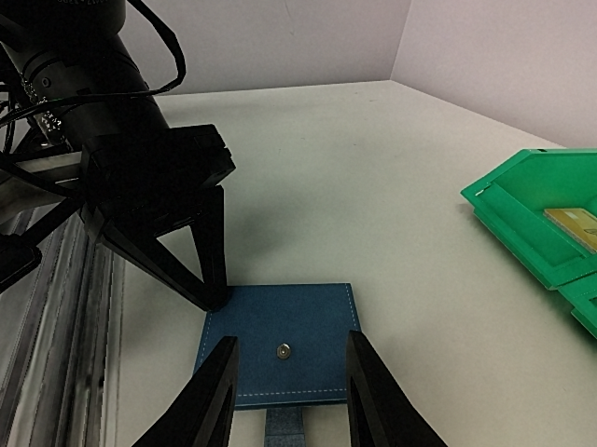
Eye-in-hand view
how far between the spot at pixel <531, 162> and the green bin at <558, 258>
=> 4.1 in or so.
Measure the spot at pixel <557, 426> to the spot at pixel <272, 314>, straight line.
=> 7.2 in or so.
How far is the spot at pixel <241, 187> away from the spot at pixel <229, 213>?
=> Roughly 2.0 in in a straight line.
